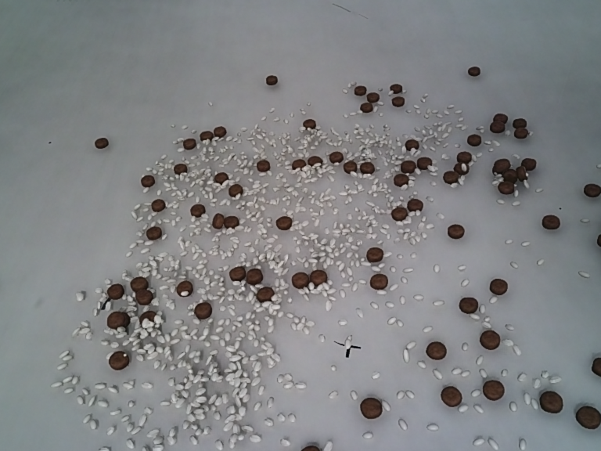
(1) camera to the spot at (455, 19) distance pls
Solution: 0.471 metres
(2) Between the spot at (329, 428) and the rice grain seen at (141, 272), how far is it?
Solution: 0.117 metres
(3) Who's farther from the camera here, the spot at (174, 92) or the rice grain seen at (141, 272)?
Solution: The spot at (174, 92)
